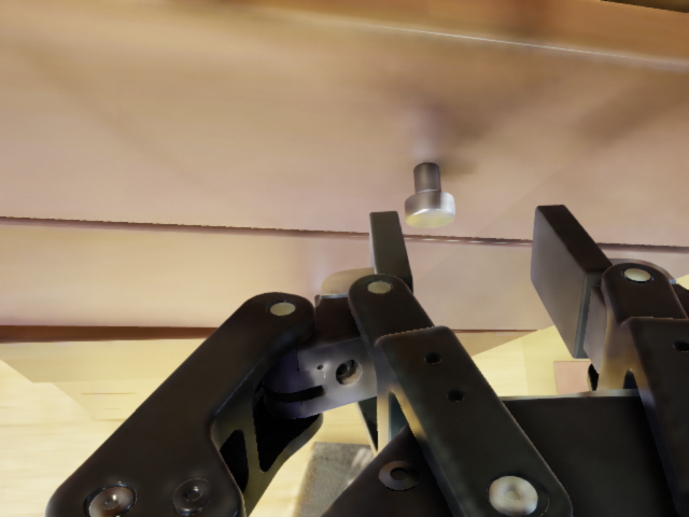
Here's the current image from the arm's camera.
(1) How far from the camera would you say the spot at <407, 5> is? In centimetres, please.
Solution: 14 centimetres.
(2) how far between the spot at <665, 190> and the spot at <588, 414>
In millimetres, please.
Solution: 154 millimetres.
